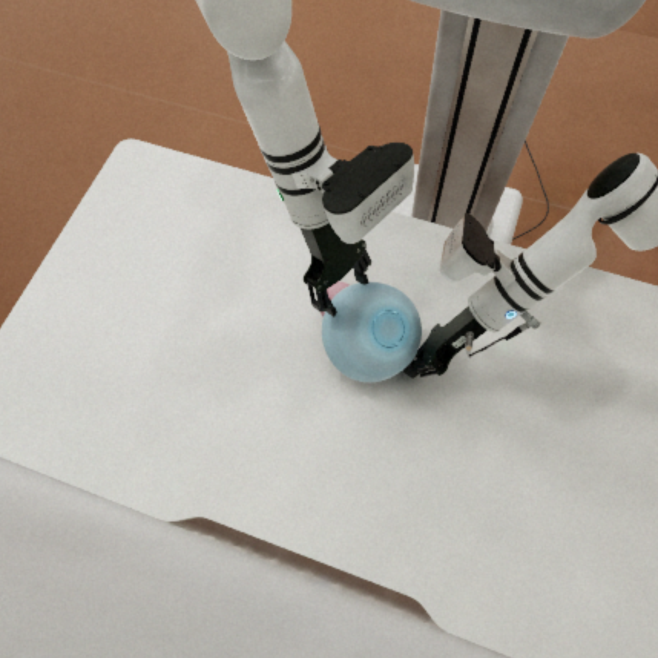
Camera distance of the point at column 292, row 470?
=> about 59.0 centimetres
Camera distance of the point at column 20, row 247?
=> about 176.1 centimetres
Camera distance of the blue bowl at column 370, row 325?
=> about 55.3 centimetres
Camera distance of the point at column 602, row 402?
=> about 58.5 centimetres
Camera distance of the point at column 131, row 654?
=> about 21.4 centimetres
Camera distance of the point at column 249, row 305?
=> about 70.9 centimetres
